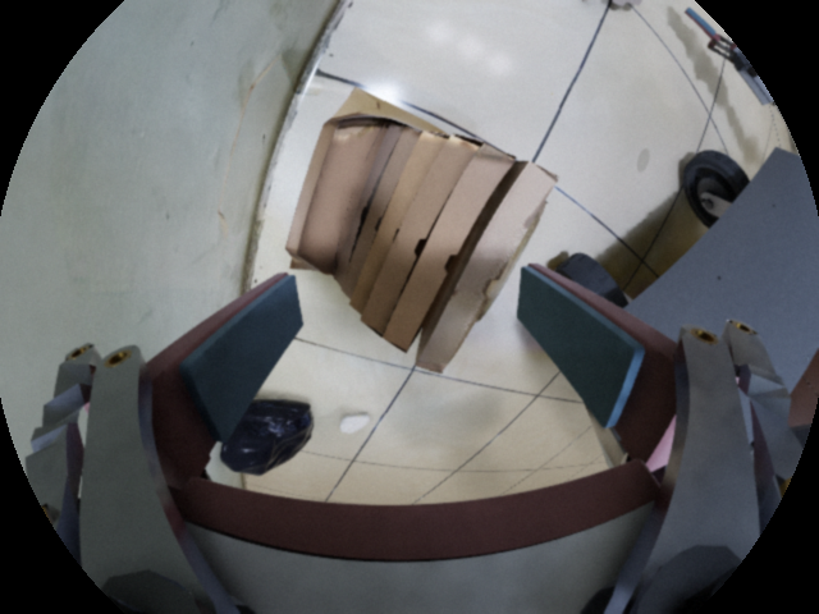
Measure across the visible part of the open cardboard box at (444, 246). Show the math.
Actual size ~ 2.5 cm
Endpoints: (428, 237), (457, 253)
Size in pixels = sqrt((457 - 428)**2 + (253 - 237)**2) = 33 px
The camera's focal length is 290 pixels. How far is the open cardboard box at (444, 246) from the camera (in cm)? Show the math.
Depth = focal length * actual size / size in pixels = 290 * 2.5 / 33 = 22.0 cm
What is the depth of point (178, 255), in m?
0.17
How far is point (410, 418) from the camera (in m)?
0.63
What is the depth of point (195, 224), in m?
0.18
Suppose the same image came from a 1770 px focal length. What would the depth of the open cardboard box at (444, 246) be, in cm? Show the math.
Depth = focal length * actual size / size in pixels = 1770 * 2.5 / 33 = 134.1 cm
